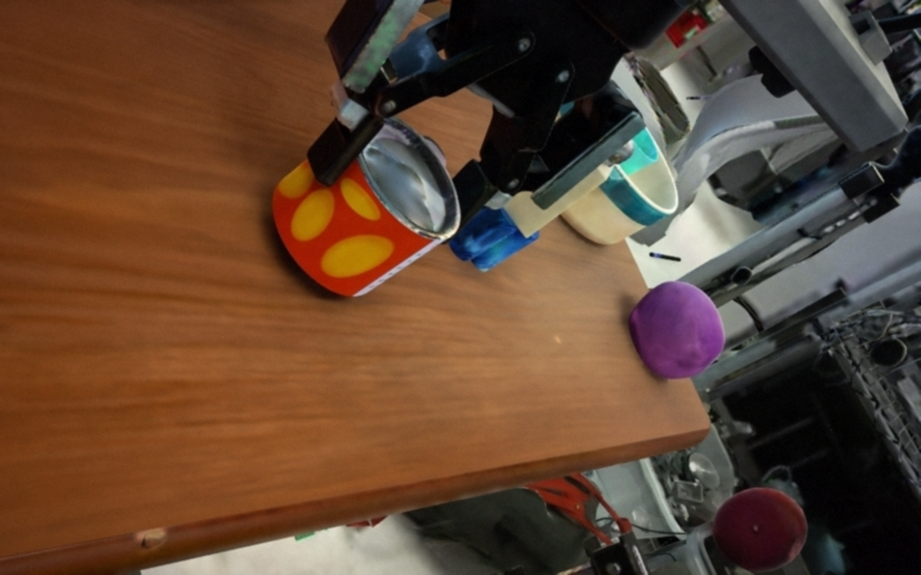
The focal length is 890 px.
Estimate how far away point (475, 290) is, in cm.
50.8
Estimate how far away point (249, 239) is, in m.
0.382
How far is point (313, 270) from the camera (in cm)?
37.9
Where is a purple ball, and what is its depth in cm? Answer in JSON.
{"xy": [696, 336], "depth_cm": 61.6}
